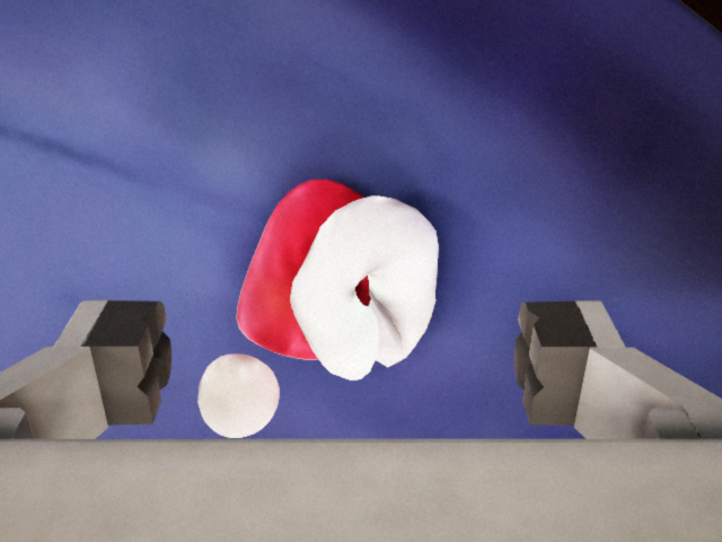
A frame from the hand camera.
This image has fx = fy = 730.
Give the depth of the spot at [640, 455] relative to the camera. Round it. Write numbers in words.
nine centimetres
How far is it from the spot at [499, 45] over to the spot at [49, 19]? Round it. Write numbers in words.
nine centimetres
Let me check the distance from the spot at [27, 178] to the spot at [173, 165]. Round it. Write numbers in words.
three centimetres
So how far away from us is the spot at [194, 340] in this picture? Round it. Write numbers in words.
eighteen centimetres
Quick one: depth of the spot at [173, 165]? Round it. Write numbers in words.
sixteen centimetres
